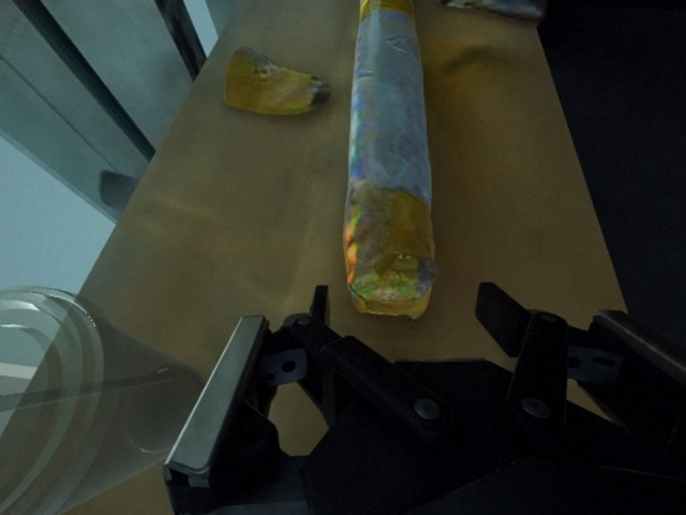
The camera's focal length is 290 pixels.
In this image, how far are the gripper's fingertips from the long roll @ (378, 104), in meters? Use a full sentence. From the fingertips, the distance to the long roll @ (378, 104) comes to 0.183 m.
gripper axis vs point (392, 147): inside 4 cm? No.
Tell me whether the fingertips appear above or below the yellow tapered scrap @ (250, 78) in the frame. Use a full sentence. The fingertips appear below the yellow tapered scrap @ (250, 78) in the frame.
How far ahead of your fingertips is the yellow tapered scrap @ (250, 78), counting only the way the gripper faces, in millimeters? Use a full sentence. The approach-axis offset between the TCP and the yellow tapered scrap @ (250, 78) is 235 mm.
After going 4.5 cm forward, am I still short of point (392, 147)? Yes.
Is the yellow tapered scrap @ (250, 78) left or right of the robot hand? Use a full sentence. In this image, the yellow tapered scrap @ (250, 78) sits on the gripper's left.
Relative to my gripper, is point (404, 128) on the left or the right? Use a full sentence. To center on point (404, 128), the arm must translate right.
